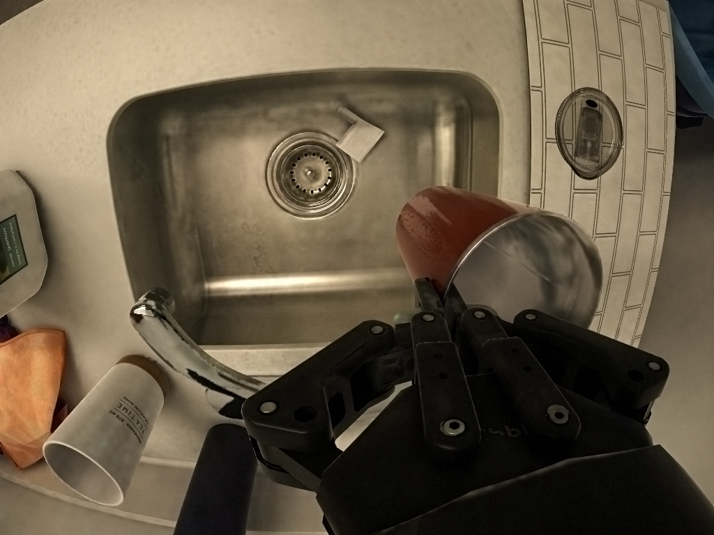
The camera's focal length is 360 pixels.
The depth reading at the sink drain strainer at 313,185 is 49.1 cm.
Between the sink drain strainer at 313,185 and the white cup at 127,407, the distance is 36.0 cm.
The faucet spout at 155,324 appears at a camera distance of 18.8 cm.
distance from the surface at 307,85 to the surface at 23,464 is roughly 71.2 cm
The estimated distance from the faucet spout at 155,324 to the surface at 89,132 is 23.9 cm.
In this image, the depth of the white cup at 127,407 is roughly 28.6 cm.
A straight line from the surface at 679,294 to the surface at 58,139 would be 94.7 cm long.
